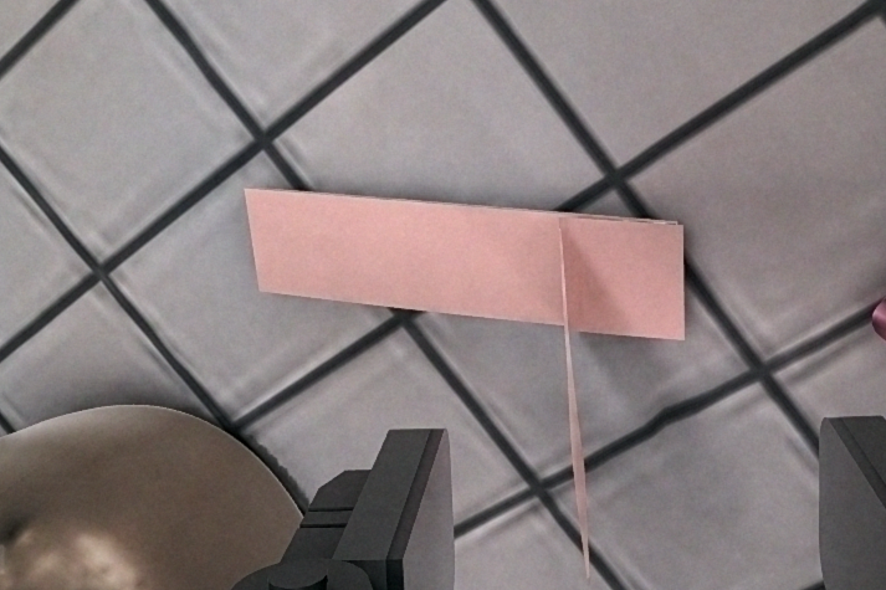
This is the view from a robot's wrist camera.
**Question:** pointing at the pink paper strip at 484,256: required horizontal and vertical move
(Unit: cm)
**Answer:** 2.2 to the left, then 2.0 up

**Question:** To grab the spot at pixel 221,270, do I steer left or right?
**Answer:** left

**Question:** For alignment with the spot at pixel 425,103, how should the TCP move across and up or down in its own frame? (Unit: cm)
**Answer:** 3.1 to the left, then 4.4 up

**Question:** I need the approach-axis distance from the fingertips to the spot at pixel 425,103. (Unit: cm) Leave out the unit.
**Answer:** 5.2

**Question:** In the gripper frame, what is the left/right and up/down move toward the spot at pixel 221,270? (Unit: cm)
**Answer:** 6.9 to the left, then 1.3 up

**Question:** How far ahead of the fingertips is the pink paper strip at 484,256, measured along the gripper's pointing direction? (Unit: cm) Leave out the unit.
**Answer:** 5.1

